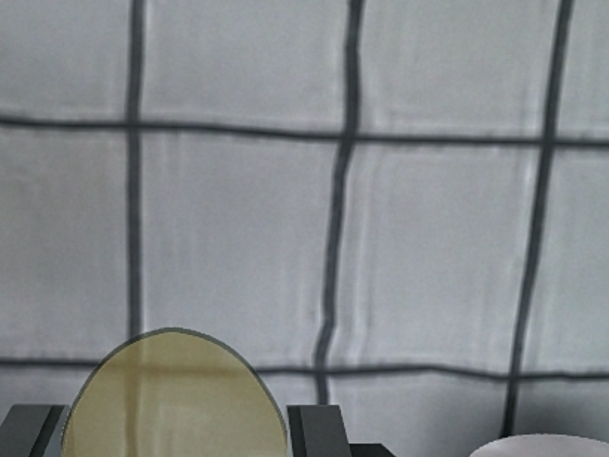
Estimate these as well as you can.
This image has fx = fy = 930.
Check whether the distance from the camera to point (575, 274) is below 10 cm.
no
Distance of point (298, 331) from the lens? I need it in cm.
18.2 cm
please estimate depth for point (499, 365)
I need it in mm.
191 mm
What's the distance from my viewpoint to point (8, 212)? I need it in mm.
170 mm
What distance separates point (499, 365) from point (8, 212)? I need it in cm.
10.2 cm
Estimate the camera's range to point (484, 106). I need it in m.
0.175 m
